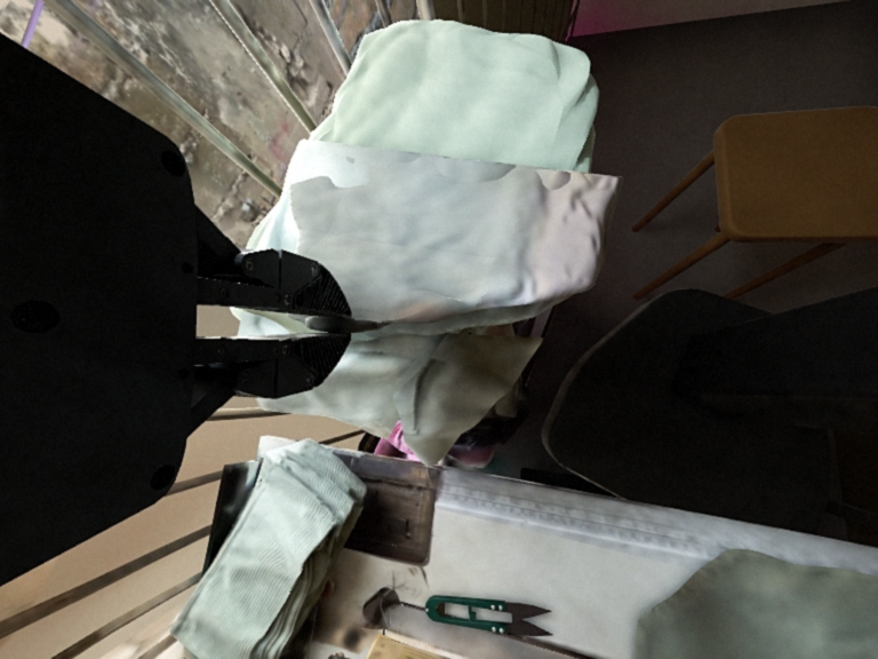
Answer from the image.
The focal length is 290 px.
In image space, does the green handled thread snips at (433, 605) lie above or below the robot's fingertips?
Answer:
below
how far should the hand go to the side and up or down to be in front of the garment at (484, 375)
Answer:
right by 100 mm, then down by 42 mm
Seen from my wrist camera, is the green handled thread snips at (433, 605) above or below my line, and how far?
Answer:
down by 297 mm
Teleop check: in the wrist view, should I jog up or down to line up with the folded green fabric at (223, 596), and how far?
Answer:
down by 270 mm
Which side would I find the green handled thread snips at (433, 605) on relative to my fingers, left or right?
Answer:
right
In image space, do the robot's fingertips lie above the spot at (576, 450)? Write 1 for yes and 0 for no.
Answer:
1
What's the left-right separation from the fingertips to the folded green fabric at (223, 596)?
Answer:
left by 158 mm
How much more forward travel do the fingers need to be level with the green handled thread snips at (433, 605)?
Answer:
127 mm
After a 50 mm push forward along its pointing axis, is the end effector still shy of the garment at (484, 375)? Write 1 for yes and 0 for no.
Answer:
1
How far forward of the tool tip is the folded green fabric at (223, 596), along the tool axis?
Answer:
82 mm
